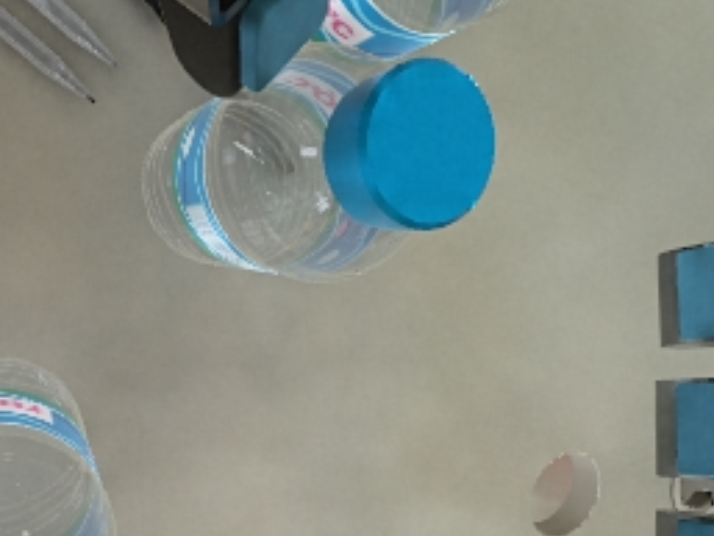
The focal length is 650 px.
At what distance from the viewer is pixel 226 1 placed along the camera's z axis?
0.100 meters

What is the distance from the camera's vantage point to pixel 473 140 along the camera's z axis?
0.442 ft

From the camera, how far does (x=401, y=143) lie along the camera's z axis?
0.127 meters

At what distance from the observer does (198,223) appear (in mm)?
191

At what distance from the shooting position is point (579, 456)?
0.403 m

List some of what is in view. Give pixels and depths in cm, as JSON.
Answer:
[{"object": "water bottle", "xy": [40, 473], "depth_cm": 12.9}]

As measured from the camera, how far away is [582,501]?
405 mm
